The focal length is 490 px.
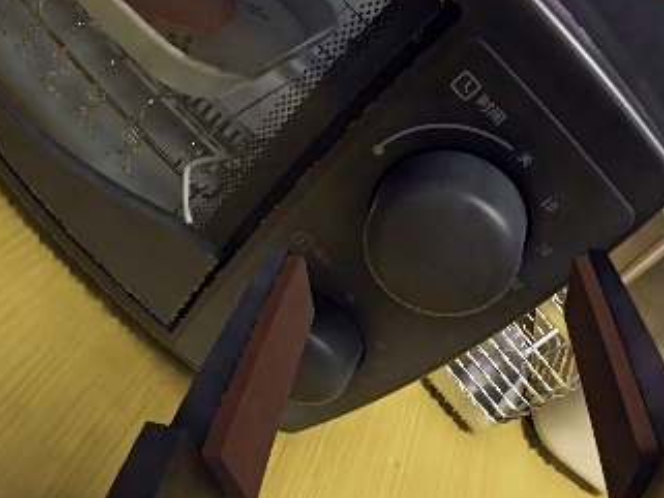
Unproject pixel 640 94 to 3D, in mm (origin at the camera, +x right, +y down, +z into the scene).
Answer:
(390, -200, 518)

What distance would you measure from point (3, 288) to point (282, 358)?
0.508ft

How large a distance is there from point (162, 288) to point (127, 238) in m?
0.02

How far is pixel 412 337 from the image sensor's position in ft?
0.46

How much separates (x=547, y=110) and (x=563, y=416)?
27.5cm

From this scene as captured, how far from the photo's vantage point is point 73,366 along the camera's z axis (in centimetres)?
17.6

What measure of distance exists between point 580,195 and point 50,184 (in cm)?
17.4

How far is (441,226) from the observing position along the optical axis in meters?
0.10

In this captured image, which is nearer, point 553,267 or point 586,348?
point 586,348

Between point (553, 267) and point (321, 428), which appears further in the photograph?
point (321, 428)

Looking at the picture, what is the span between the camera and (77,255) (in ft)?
0.59

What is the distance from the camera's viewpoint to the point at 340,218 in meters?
0.12

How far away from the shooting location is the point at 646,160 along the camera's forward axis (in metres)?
0.09

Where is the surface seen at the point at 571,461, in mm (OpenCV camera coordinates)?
(164, 159, 302)

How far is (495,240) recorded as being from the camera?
94mm

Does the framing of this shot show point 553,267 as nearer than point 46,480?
Yes

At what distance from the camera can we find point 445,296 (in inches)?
4.13

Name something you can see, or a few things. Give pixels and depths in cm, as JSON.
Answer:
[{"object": "wire utensil basket", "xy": [454, 391], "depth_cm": 27.9}]
